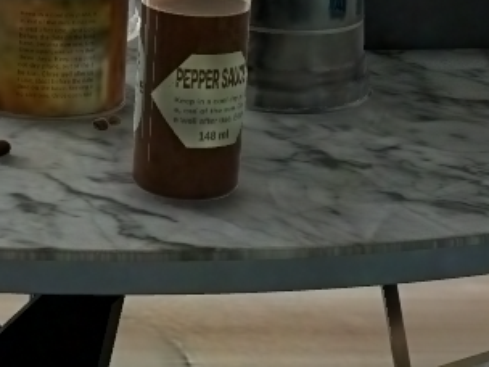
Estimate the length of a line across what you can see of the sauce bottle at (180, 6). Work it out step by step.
Actual span ≈ 4.6 cm
Opposite edges: (141, 4), (250, 10)
Span in the image = √((250 − 141)² + (10 − 4)²) = 109 px
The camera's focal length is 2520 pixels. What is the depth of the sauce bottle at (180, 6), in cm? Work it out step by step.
Depth = focal length × actual span / span in the image = 2520 × 4.6 / 109 = 106.3 cm
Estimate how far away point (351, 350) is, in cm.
298.2
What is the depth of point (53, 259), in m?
0.997
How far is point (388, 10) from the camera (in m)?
1.340
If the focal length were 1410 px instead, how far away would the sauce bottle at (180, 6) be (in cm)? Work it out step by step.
Depth = focal length × actual span / span in the image = 1410 × 4.6 / 109 = 59.5 cm
